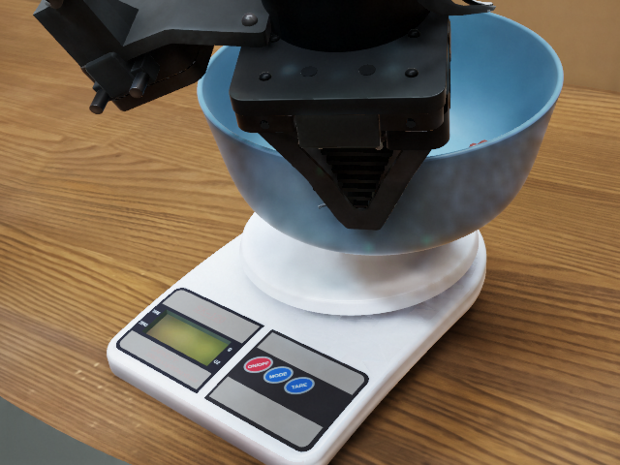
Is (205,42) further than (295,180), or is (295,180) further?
(295,180)

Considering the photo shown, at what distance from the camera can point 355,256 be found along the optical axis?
1.677 feet

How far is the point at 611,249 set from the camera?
0.561 meters

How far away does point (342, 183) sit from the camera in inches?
13.50

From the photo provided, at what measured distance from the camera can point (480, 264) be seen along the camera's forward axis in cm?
51.9

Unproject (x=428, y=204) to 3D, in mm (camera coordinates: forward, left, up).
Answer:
(361, -49, 11)

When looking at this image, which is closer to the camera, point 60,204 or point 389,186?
point 389,186

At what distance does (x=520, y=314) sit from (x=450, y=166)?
0.197m

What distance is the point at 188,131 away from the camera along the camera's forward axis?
753 mm

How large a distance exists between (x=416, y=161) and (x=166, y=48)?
96 mm

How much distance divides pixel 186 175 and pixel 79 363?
0.708 feet

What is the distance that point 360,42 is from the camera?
0.888ft

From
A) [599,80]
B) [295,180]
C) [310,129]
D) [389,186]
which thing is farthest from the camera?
[599,80]

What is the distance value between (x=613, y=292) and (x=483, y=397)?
121 mm

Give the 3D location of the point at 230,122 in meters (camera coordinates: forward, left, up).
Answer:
(0.440, 0.040, 0.055)

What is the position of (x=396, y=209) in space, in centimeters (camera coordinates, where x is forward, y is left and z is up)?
(36.1, -3.6, 0.9)

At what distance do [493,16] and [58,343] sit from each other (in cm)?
31.4

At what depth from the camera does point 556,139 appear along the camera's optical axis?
26.99 inches

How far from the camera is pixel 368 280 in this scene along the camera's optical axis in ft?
1.611

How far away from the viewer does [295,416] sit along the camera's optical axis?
43.8cm

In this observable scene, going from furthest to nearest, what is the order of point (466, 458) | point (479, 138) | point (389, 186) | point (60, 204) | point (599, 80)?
point (599, 80), point (60, 204), point (479, 138), point (466, 458), point (389, 186)

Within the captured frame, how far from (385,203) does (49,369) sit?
264 mm

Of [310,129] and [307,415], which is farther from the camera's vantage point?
[307,415]
